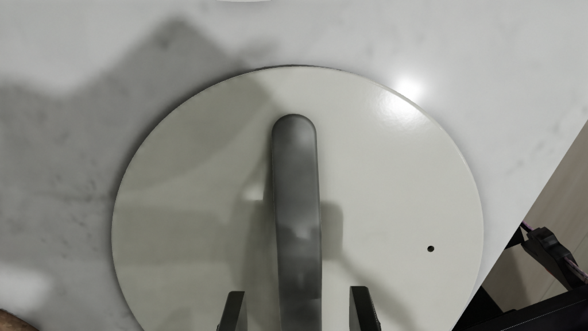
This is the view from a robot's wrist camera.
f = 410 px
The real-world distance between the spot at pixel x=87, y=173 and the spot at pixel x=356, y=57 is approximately 5.9 inches.
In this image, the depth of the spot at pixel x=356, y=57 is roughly 7.8 inches.
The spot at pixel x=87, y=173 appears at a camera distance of 8.4 inches.
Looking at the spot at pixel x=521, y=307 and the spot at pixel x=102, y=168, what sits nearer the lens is the spot at pixel x=102, y=168.
